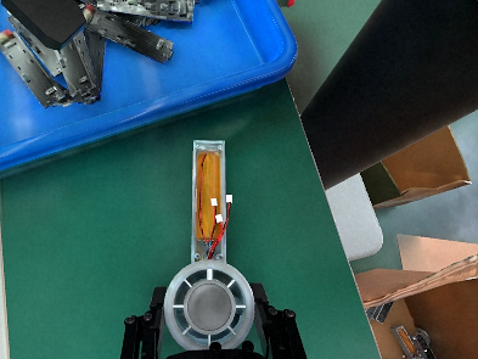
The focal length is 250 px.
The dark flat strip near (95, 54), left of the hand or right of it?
Left.
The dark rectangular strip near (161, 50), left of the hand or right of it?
Left.
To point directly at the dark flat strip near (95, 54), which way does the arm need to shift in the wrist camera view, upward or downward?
Up.
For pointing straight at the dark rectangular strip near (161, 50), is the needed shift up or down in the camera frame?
Up.
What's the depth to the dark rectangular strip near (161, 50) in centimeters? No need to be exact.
24 centimeters.
